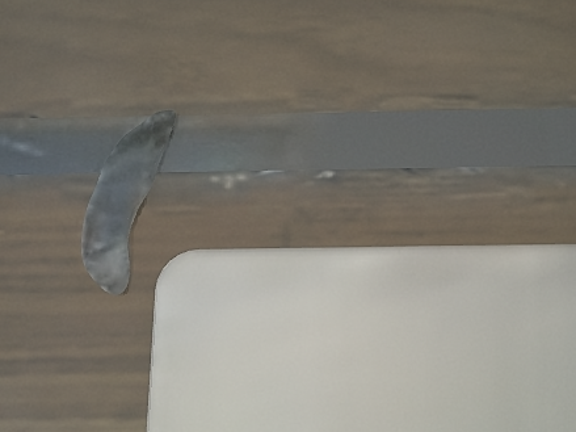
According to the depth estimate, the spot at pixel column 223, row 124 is 28 centimetres from the camera.
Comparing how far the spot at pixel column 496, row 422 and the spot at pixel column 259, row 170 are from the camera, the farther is the spot at pixel column 259, row 170.
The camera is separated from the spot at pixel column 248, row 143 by 28 centimetres.
